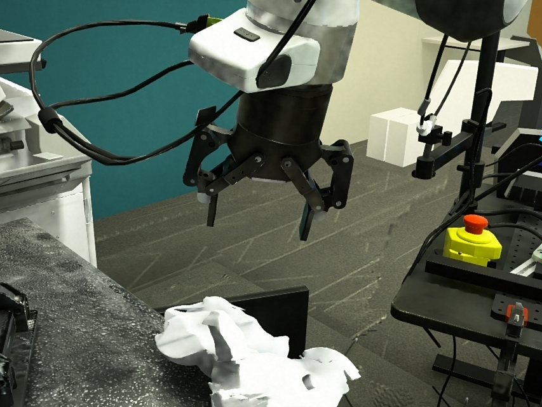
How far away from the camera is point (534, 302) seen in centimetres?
88.5

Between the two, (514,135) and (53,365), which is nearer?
(53,365)

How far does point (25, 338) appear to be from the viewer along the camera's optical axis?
565mm

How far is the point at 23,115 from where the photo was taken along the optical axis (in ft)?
3.933

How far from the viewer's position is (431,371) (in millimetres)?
1901

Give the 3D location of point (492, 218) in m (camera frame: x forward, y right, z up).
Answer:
(1.216, 0.476, -0.032)

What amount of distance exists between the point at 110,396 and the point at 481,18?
1.444 ft

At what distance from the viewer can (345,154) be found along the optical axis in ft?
1.645

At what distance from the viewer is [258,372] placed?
1.517ft

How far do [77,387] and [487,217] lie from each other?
0.953 metres

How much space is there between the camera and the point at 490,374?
6.027ft

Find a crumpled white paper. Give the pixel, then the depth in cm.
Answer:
[240, 381], 45.1 cm

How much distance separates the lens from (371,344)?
6.651 ft

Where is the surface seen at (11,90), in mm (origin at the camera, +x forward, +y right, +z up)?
(1232, -552, 240)

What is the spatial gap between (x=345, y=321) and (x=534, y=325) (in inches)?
53.10

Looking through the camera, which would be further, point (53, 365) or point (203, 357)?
point (53, 365)

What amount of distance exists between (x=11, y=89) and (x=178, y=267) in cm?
135.6

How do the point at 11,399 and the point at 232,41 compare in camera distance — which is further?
the point at 11,399
